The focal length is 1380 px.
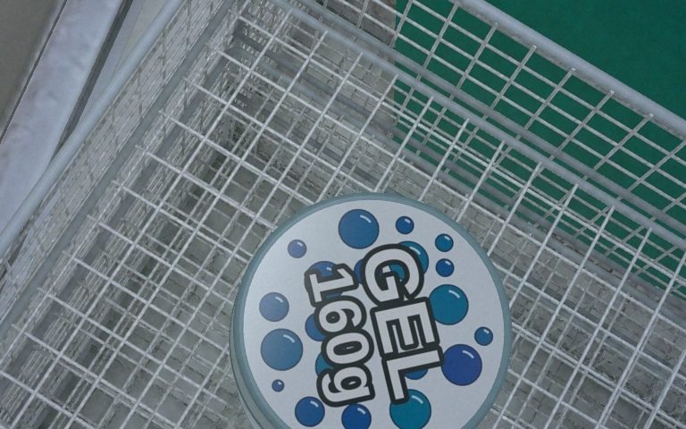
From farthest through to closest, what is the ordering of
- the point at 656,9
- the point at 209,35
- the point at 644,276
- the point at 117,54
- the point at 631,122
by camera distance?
the point at 117,54
the point at 644,276
the point at 631,122
the point at 656,9
the point at 209,35

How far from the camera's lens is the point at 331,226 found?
330mm

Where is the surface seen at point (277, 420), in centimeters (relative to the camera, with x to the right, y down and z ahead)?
(-1.5, 4.7, 31.8)

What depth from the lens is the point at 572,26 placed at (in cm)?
48.0

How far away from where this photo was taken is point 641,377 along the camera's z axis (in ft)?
2.019

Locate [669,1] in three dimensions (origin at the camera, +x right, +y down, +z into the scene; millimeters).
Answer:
(104, -68, 442)

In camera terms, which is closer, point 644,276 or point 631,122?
point 631,122

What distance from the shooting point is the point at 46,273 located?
392mm

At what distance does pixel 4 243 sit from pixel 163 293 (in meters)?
0.262

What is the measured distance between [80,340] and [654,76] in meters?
0.254

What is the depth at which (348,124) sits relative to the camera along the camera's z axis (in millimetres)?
631

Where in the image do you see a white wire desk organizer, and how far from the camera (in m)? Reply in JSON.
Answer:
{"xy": [220, 115], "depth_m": 0.410}

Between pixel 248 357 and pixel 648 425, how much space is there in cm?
13.6

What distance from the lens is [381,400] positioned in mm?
321

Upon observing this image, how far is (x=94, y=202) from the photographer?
39.9 cm

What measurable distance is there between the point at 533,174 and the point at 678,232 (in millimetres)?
154

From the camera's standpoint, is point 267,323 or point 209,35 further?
point 209,35

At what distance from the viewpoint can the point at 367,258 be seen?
1.080 feet
